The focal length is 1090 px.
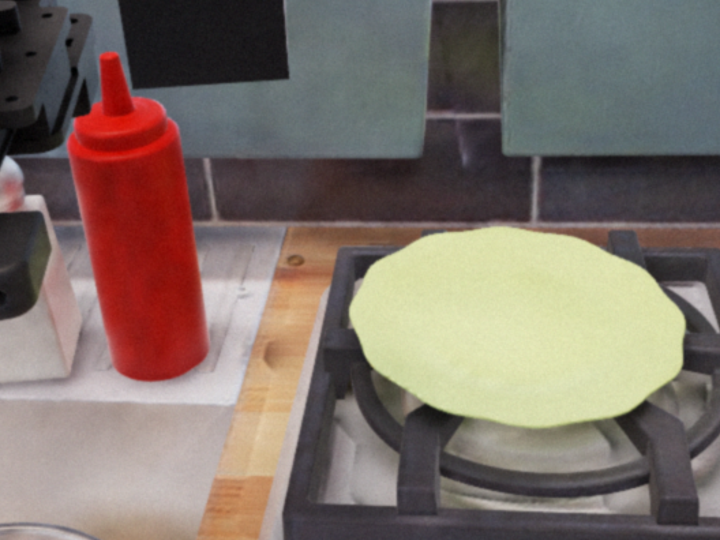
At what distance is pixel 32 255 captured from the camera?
19.2cm

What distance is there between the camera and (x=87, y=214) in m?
0.34

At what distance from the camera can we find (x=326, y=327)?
1.161 feet

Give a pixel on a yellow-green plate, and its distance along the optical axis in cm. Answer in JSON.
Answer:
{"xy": [547, 351], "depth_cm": 32.1}

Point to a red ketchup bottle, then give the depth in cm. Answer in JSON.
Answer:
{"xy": [150, 247], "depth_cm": 34.1}

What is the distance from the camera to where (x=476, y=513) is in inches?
11.07

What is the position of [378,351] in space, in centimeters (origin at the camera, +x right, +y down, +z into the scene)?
(0.5, 2.3, 31.2)

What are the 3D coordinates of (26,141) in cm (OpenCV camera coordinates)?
(-6.6, -2.5, 21.4)

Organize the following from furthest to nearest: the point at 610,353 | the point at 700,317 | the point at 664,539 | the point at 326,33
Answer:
the point at 326,33 > the point at 700,317 > the point at 610,353 > the point at 664,539

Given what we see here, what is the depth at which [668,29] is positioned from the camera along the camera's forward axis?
35.5 centimetres

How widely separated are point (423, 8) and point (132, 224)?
0.12m

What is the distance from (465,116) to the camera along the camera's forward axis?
1.379ft

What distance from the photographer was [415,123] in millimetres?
388

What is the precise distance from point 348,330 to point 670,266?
122 mm

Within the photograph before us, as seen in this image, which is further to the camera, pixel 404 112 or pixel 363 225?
pixel 363 225

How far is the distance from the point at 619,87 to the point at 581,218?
79 mm

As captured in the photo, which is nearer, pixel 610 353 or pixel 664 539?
pixel 664 539

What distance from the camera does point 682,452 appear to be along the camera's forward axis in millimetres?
284
